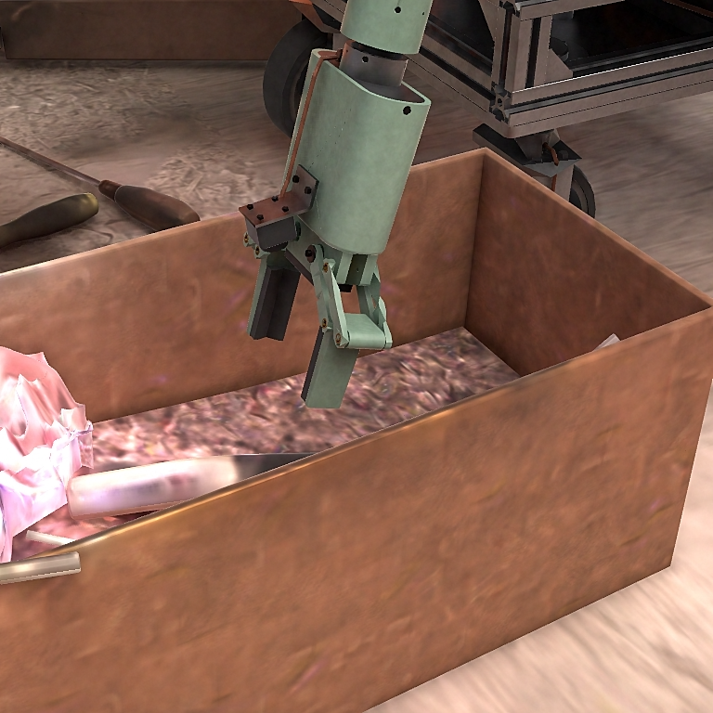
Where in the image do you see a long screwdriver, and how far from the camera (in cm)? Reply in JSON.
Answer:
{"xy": [163, 215], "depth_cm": 140.5}

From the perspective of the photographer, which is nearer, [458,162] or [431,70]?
[458,162]

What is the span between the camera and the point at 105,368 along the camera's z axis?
102.3cm

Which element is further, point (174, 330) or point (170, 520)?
point (174, 330)

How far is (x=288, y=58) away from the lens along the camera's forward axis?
149.5 cm

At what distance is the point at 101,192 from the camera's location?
4.844ft

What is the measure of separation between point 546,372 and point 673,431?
0.151 metres

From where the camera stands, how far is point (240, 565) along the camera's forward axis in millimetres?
801

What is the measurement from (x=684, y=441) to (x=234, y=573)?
1.157 ft

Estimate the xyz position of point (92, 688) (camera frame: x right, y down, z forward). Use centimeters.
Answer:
(-14.3, 18.0, 78.5)

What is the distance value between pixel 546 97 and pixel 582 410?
33.0cm

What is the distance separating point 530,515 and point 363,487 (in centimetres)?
15.5

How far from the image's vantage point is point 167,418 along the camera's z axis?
1.054m

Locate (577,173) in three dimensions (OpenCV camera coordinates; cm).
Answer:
(19.6, -16.3, 128.5)

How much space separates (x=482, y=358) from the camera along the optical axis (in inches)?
45.65

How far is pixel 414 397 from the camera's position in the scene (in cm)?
110.8

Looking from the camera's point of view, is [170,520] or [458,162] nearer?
[170,520]

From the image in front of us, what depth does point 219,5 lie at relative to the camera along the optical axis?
5.701 feet
